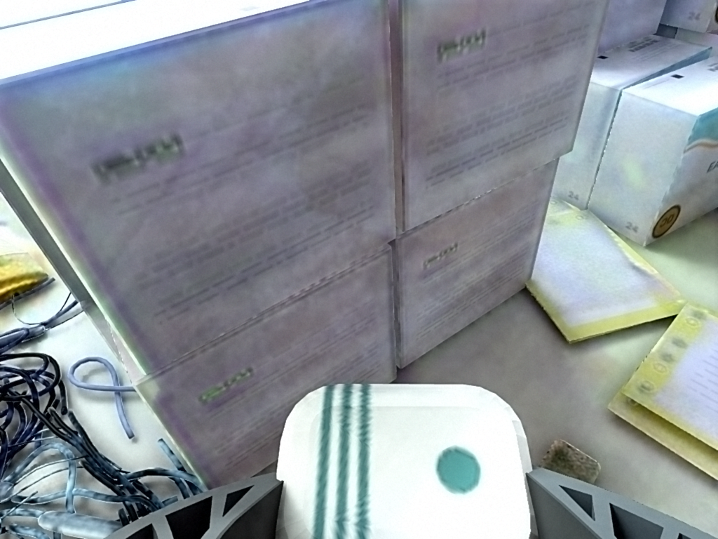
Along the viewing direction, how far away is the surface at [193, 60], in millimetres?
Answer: Its depth is about 105 mm.
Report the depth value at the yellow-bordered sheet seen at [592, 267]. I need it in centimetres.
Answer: It's about 28.2 cm away.
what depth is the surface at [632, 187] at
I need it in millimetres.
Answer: I'd estimate 288 mm.
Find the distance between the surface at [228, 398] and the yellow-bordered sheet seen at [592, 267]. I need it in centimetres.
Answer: roughly 22.6 cm
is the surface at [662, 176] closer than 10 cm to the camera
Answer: no
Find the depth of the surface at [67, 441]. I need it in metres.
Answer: The surface at [67, 441] sits about 0.217 m away.
